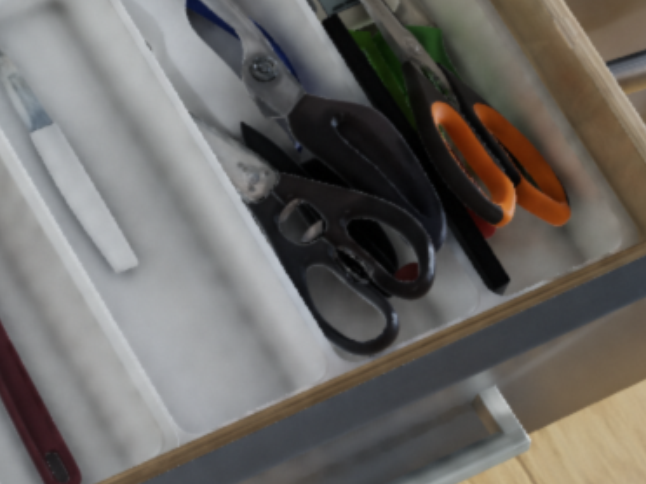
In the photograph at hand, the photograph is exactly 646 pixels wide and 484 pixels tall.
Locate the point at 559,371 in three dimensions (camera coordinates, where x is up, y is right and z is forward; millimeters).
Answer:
(-65, 119, 1857)

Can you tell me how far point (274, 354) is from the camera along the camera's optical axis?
6.105 feet

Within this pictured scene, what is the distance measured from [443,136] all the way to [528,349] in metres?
0.193

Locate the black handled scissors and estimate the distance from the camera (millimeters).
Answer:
(343, 136), 1879 millimeters

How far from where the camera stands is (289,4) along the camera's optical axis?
1.920m

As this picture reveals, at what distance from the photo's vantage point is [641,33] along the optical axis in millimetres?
2502

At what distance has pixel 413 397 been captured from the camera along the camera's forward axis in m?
1.753

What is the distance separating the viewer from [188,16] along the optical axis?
1945 millimetres

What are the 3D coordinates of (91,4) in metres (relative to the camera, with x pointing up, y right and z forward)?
(0.123, -0.120, 1.899)

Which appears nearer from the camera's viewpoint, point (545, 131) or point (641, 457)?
point (545, 131)

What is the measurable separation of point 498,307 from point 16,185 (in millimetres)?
246

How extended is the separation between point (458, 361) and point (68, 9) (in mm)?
307

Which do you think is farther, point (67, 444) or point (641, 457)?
point (641, 457)

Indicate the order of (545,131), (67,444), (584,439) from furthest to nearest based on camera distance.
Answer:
(584,439), (545,131), (67,444)

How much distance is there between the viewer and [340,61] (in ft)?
6.252

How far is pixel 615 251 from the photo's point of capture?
1898 millimetres

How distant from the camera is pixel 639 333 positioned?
6.159ft

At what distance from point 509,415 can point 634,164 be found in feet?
0.549
